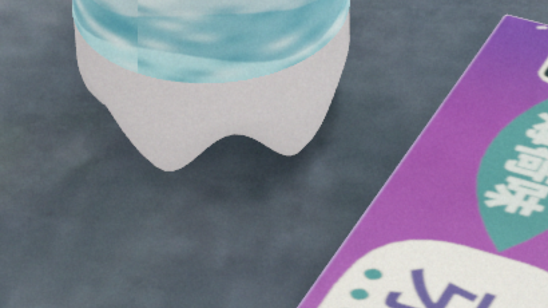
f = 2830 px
Estimate, in the real 3D scene, the distance from the spot at (543, 52) to the spot at (278, 164).
A: 10.3 cm
B: 15.7 cm
C: 4.4 cm
D: 6.8 cm
D
depth from camera for the spot at (461, 213)
A: 55.4 cm
B: 26.7 cm
C: 12.9 cm
A
Would you say the spot at (20, 161) sits under 100 cm away from the camera?
A: No
B: Yes
B
Report the depth value at the spot at (154, 297).
A: 59.1 cm
B: 118.2 cm
C: 236.6 cm
A
